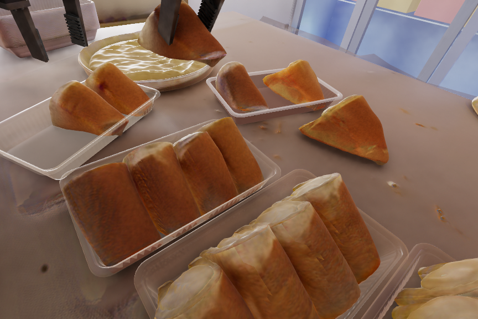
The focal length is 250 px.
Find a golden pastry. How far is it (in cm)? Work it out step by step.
Pixel: (363, 138)
Edges: (341, 150), (362, 95)
Span in pixels = sqrt((362 - 341)^2 + (150 - 95)^2) = 59 px
True span: about 7.8 cm
Depth = focal length * true span / span in pixels = 250 * 7.8 / 59 = 33.1 cm
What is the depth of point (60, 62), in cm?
52.5
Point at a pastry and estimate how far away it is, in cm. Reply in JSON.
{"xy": [233, 74], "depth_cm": 38.6}
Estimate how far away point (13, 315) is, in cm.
19.4
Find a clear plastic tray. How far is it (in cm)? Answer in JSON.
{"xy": [19, 133], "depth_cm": 33.4}
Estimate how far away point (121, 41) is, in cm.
59.7
